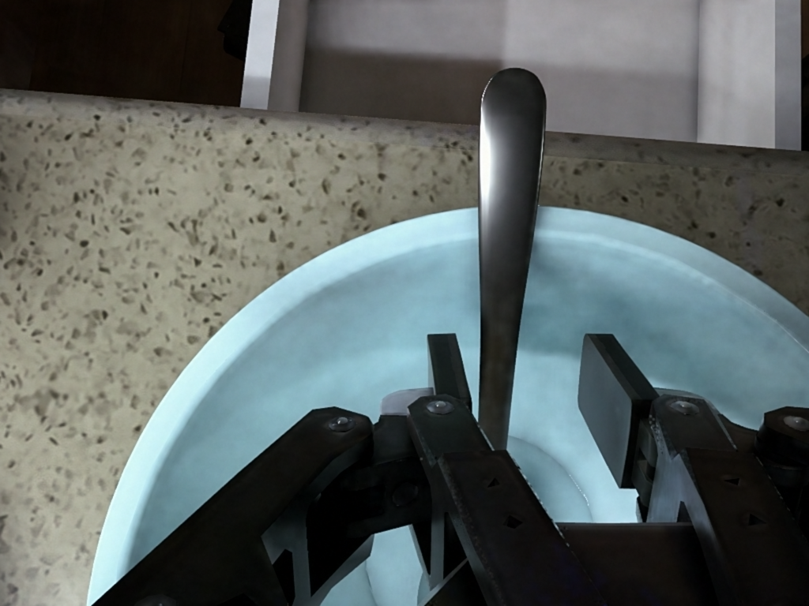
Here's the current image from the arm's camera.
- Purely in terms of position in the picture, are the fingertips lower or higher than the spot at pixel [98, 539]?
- Higher.
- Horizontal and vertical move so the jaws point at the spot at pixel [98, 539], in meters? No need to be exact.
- Left: 0.13 m and down: 0.07 m.
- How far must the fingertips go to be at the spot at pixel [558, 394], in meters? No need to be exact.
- 0.05 m.
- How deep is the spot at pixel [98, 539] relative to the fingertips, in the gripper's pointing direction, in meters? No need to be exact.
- 0.02 m.
